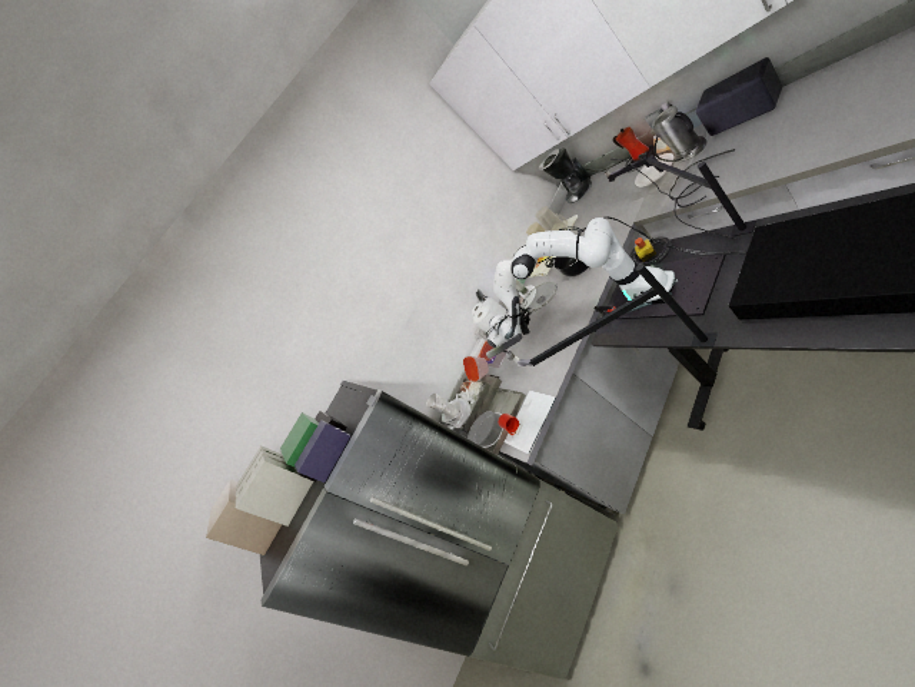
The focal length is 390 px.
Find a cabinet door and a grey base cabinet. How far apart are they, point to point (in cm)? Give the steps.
Cabinet door: pixel (552, 59), depth ~ 191.4 cm
Grey base cabinet: pixel (589, 444), depth ~ 205.8 cm
Difference across the image ~ 194.9 cm
Depth difference = 205.8 - 191.4 = 14.4 cm
Distance = sqrt(difference across the image**2 + depth difference**2) = sqrt(194.9**2 + 14.4**2) = 195.4 cm
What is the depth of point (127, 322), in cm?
169.8
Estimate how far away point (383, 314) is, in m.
2.272
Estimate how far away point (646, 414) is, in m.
2.294
